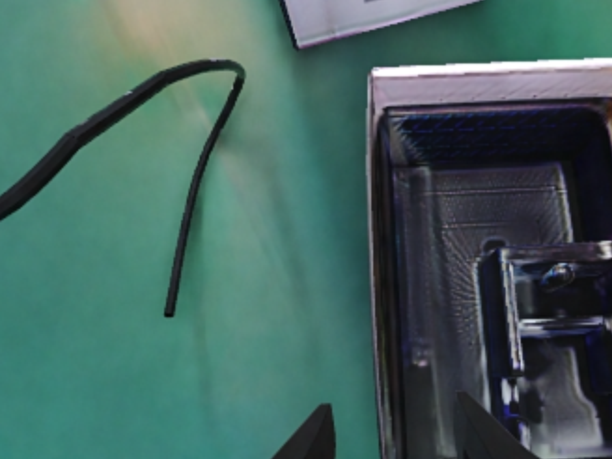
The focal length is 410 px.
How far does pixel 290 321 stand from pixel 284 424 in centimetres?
4.8

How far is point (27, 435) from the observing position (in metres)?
0.214

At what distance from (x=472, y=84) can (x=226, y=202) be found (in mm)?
135

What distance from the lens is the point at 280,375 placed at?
197 mm

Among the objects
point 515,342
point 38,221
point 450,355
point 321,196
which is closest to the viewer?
point 515,342

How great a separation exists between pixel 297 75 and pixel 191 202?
93mm

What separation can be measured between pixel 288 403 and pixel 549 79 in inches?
7.20

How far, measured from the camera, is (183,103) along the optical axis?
0.858 ft

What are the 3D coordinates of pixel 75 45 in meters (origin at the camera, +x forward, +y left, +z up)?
(0.289, 0.122, 0.099)

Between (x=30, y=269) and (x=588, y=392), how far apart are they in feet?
0.916

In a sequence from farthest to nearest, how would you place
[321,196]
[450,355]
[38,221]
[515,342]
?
[38,221] → [321,196] → [450,355] → [515,342]

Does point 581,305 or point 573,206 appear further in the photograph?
point 573,206

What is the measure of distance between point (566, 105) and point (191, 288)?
196 mm

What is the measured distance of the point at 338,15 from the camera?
0.242 meters

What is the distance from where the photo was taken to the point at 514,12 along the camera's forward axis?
240 mm

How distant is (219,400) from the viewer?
0.200 m

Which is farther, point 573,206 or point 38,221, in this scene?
point 38,221

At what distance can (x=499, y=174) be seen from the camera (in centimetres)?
20.4

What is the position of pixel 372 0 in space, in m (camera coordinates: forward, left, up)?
(0.237, -0.039, 0.119)

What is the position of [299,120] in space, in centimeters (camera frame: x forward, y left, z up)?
(24.4, -0.1, 5.7)

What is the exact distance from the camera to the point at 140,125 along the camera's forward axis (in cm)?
26.2

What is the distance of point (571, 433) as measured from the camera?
0.493 feet
